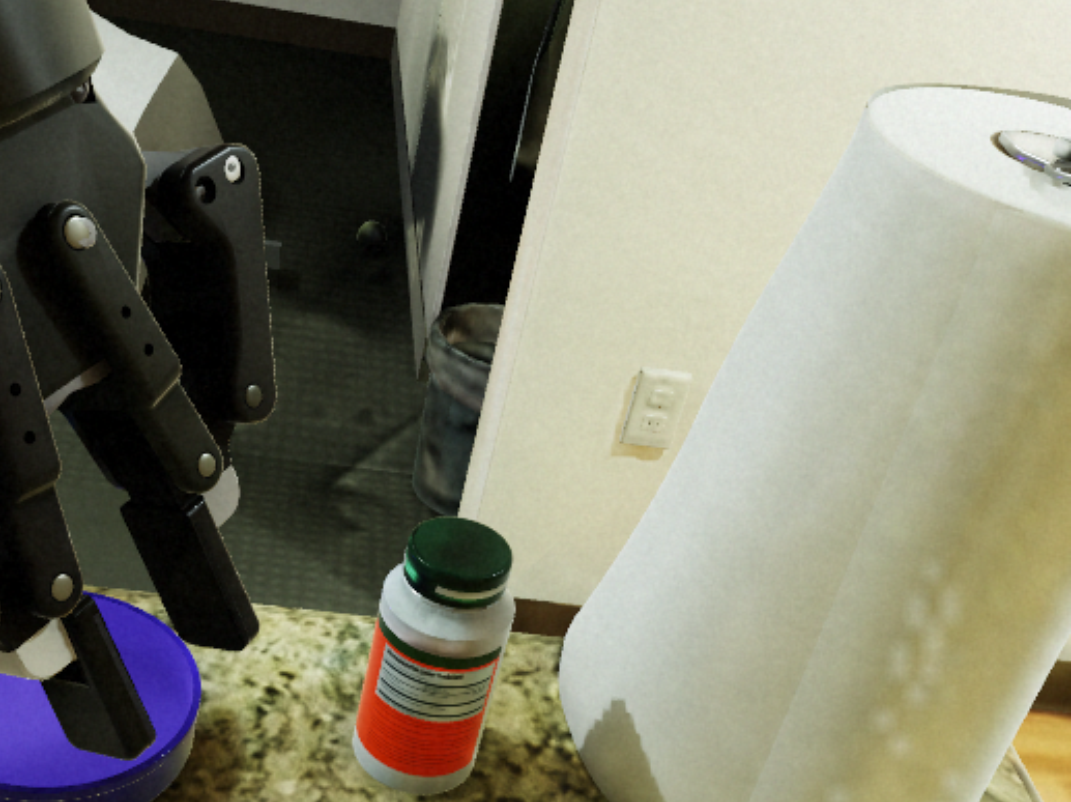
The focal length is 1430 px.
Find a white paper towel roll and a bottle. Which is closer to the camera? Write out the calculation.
White paper towel roll: pixel (895, 338), depth ≈ 43.4 cm
Bottle: pixel (417, 639), depth ≈ 52.2 cm
Depths: 43.4 < 52.2
Answer: white paper towel roll
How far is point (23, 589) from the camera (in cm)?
26.4
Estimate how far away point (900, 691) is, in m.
0.48
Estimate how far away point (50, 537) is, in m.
0.27
